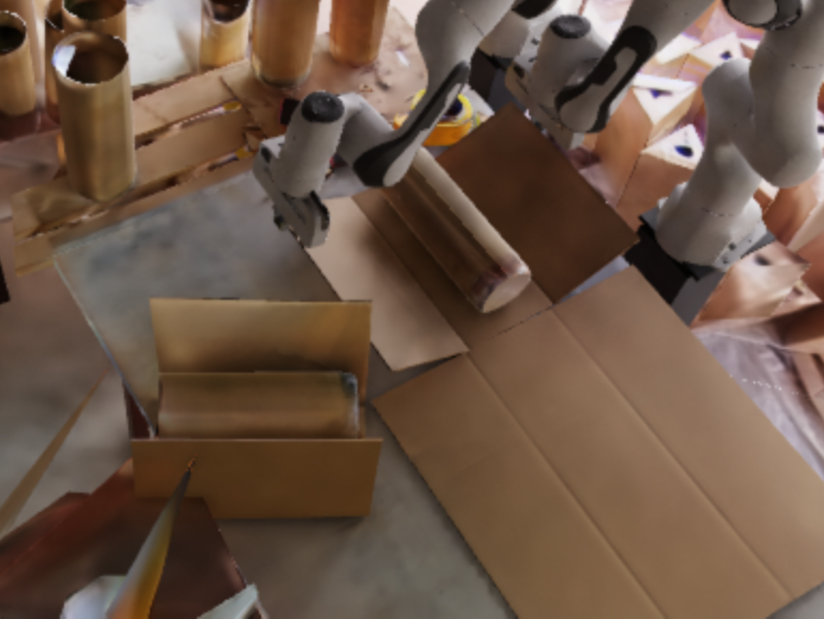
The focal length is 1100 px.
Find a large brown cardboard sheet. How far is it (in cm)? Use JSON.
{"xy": [568, 403], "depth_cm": 191.0}
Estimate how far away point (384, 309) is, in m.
1.937
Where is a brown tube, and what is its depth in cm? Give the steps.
Pixel: (465, 230)
Edges: (430, 254), (480, 212)
Size in pixels = √((480 − 430)² + (254 − 212)²) = 65 px
True size ≈ 11.9 cm
Distance from the camera = focal length × true size ÷ size in pixels = 1100 × 11.9 ÷ 65 = 201.4 cm
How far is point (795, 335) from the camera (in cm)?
293.6
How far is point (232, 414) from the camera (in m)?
1.734
